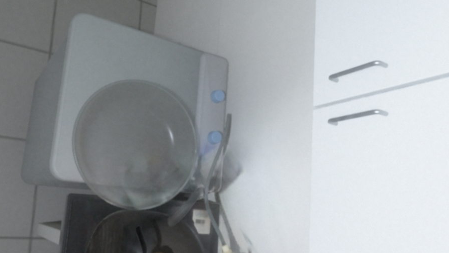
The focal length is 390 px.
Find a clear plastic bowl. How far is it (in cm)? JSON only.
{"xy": [135, 129], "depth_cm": 134.3}
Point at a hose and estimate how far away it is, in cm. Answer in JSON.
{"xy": [206, 200], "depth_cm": 126.0}
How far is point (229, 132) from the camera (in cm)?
151.4
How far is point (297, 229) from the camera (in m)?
1.139
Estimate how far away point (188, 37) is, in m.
1.952
